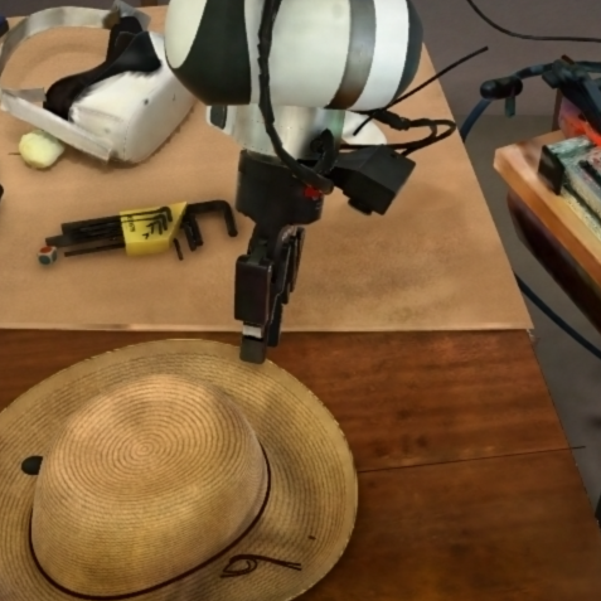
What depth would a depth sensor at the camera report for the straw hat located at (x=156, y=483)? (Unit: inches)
34.9 in
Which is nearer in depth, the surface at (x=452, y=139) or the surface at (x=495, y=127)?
the surface at (x=452, y=139)
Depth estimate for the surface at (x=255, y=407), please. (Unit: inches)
40.8 in
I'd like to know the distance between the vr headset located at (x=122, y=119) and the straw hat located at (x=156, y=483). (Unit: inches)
20.2 in
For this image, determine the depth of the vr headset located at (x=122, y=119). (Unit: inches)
49.9 in
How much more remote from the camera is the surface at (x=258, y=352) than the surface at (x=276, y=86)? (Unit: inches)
7.1 in
